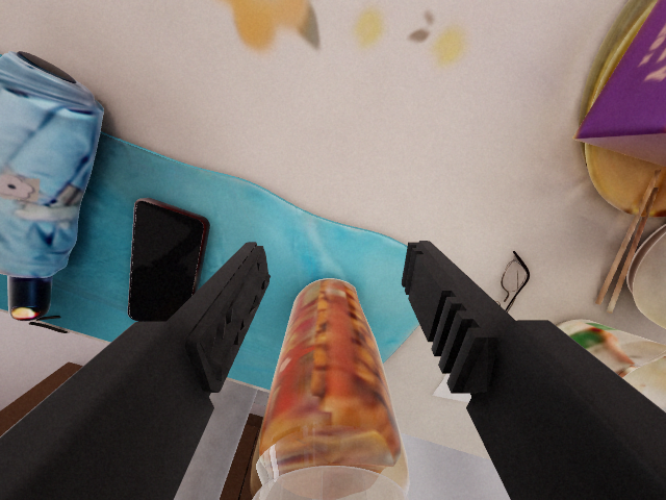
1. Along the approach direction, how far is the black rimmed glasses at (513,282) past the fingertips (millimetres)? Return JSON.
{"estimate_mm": 172}
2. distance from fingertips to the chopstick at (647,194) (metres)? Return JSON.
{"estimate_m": 0.383}
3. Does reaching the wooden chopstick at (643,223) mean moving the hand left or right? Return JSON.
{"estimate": "right"}
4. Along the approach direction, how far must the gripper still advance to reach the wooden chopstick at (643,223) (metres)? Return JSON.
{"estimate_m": 0.174}
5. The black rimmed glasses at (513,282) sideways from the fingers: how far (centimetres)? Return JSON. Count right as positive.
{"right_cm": 23.8}
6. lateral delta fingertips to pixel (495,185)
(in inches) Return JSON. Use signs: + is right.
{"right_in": 7.3}
